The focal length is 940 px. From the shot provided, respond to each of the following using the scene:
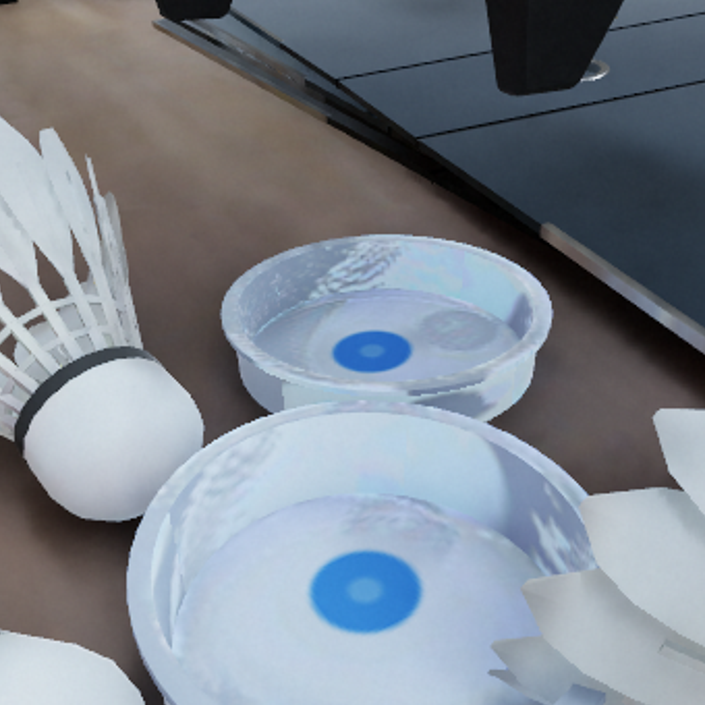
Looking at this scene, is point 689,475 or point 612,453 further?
point 612,453

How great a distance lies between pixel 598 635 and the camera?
0.10m

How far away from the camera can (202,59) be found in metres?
0.42

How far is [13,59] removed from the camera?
0.44 metres

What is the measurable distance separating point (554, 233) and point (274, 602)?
11.2 centimetres

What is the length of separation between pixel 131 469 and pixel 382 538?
0.130 feet

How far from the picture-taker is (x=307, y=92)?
1.128 ft

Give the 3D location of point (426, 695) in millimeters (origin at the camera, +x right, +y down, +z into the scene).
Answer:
(9, 44, 121)

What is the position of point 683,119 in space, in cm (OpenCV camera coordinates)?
(9.2, -6.5, 26.9)

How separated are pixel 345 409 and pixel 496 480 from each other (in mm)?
26

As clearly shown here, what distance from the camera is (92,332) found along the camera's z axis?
6.08 inches

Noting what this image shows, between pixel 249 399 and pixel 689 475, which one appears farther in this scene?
pixel 249 399

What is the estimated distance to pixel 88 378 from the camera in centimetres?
14.5

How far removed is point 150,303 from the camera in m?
0.22

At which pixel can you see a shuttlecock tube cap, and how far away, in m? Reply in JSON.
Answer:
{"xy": [307, 571], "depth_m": 0.140}

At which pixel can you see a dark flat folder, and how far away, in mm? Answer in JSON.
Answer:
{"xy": [415, 160], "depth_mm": 280}

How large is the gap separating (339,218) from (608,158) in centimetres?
7.1

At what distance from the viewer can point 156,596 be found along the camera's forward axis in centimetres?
12.3

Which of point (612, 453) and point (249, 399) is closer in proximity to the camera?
point (612, 453)
